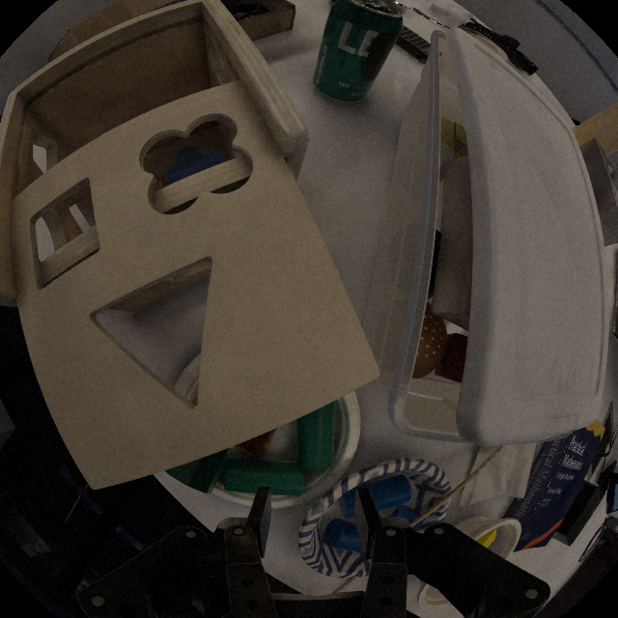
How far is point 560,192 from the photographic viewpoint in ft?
0.429

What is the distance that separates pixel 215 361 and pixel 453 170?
217 mm

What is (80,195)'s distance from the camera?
0.138 metres

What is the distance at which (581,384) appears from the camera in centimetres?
12.2

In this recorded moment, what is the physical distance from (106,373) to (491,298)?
0.489ft

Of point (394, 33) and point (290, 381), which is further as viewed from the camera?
point (394, 33)

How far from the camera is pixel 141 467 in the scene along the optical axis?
73mm

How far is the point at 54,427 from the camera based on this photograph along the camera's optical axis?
29.74 inches

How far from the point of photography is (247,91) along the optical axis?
0.086 meters

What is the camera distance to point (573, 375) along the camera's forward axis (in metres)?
0.118

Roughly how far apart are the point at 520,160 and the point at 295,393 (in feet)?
0.609

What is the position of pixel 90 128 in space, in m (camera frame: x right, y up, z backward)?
(-0.158, 0.130, -0.122)

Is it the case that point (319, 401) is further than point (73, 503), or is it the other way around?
point (73, 503)

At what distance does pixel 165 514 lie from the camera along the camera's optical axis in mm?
825

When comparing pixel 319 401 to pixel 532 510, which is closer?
pixel 319 401

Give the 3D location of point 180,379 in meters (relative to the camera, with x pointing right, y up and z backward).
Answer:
(-0.095, -0.052, -0.183)

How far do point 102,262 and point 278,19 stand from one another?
0.372 m
